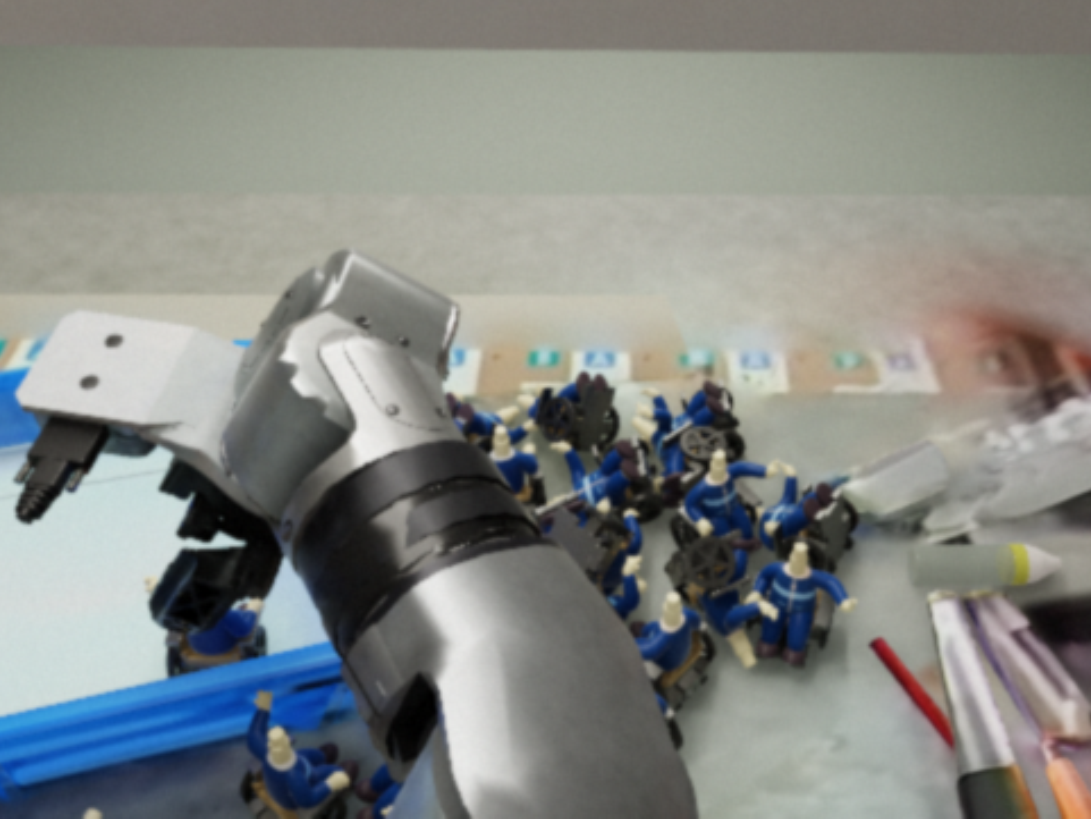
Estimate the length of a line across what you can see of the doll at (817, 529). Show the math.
Physical span ≈ 4.8 cm
Edges: (771, 506), (852, 547)
Span in pixels = sqrt((852 - 771)^2 + (547 - 506)^2) = 91 px
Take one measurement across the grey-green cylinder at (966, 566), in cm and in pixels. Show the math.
Physical span ≈ 8.1 cm
Edges: (907, 566), (1060, 566)
Span in pixels = 1060 - 907 = 153 px
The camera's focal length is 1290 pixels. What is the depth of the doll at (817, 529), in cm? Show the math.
Distance from the camera = focal length * physical span / span in pixels = 1290 * 4.8 / 91 = 68.0 cm
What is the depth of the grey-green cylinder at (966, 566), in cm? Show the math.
Distance from the camera = focal length * physical span / span in pixels = 1290 * 8.1 / 153 = 68.3 cm
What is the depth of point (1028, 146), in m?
1.03
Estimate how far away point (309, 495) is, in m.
0.34
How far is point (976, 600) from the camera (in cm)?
65.5
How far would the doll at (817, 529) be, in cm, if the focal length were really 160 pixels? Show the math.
Distance from the camera = focal length * physical span / span in pixels = 160 * 4.8 / 91 = 8.4 cm
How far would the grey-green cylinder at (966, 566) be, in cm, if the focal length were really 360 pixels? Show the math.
Distance from the camera = focal length * physical span / span in pixels = 360 * 8.1 / 153 = 19.1 cm
